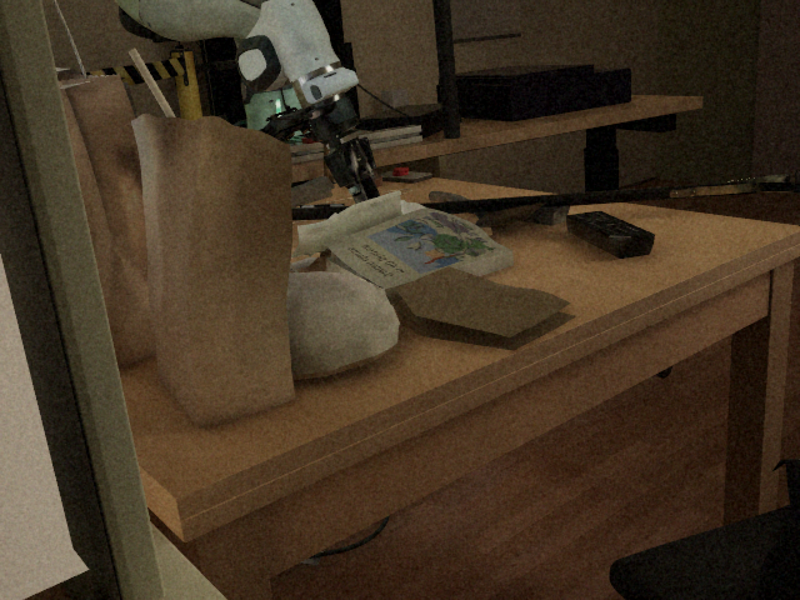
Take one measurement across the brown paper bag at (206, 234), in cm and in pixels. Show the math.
Actual size ≈ 13.5 cm
Endpoints: (146, 240), (292, 226)
Apparent size = sqrt((292 - 146)^2 + (240 - 226)^2) = 147 px
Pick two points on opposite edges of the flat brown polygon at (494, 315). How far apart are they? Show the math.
Actual size ≈ 17.0 cm
Endpoints: (397, 291), (552, 330)
Apparent size = sqrt((552 - 397)^2 + (330 - 291)^2) = 160 px
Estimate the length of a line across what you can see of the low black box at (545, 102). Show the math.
Actual size ≈ 9.0 cm
Endpoints: (543, 80), (547, 115)
Apparent size = sqrt((547 - 543)^2 + (115 - 80)^2) = 35 px
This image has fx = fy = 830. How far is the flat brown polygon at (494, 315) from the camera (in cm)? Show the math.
Distance from the camera = focal length * actual size / apparent size = 830 * 17.0 / 160 = 88.2 cm
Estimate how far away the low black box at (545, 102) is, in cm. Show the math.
Distance from the camera = focal length * actual size / apparent size = 830 * 9.0 / 35 = 213.4 cm
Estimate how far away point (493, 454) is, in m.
0.806
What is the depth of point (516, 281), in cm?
97.8
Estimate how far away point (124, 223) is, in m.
0.818
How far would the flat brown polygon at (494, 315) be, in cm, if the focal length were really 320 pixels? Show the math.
Distance from the camera = focal length * actual size / apparent size = 320 * 17.0 / 160 = 34.0 cm
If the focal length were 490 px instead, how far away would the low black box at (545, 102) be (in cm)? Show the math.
Distance from the camera = focal length * actual size / apparent size = 490 * 9.0 / 35 = 126.0 cm
